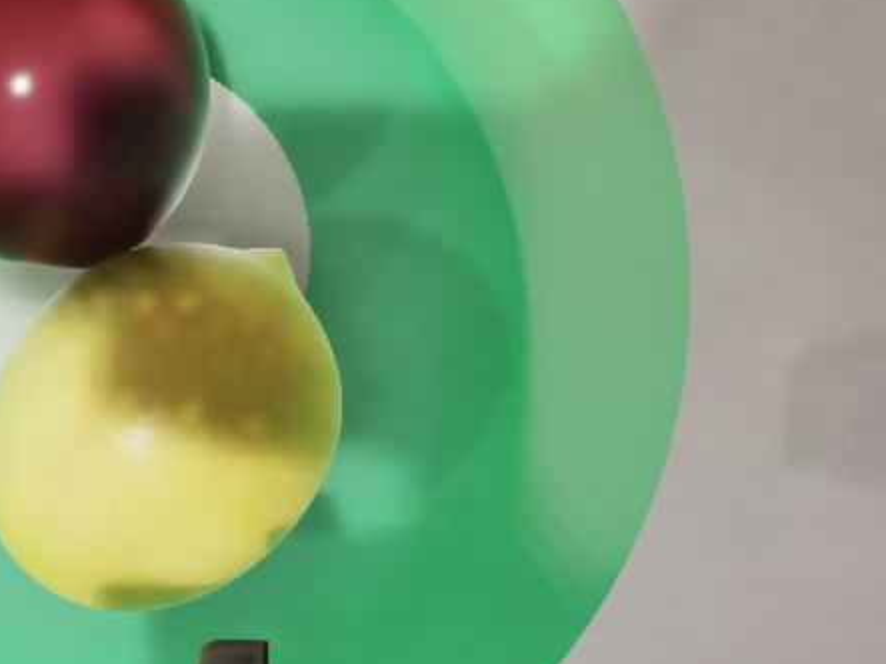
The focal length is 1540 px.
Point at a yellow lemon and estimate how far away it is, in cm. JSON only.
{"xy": [101, 499], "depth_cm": 21.9}
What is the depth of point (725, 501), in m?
0.29
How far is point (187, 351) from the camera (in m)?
0.22
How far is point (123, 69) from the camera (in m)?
0.21
